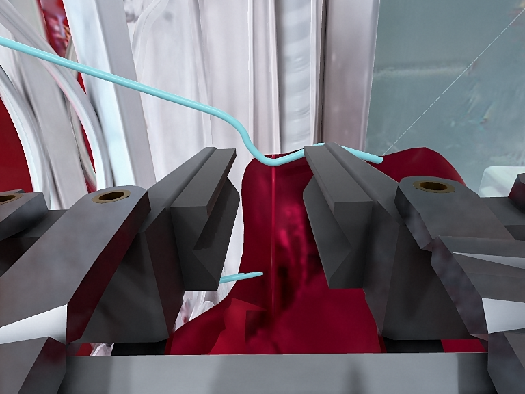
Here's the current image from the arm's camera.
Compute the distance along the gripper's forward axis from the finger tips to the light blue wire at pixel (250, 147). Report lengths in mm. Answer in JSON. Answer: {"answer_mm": 11}
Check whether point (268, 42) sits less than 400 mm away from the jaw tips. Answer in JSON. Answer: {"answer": true}
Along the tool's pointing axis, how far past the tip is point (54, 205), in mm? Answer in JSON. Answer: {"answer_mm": 115}
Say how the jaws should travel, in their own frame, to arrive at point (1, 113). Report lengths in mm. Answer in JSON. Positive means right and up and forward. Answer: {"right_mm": -309, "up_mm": 0, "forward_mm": 221}
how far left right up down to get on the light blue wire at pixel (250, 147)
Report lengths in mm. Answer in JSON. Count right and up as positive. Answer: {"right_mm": -8, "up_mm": 9}
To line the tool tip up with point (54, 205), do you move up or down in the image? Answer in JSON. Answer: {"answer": "down"}
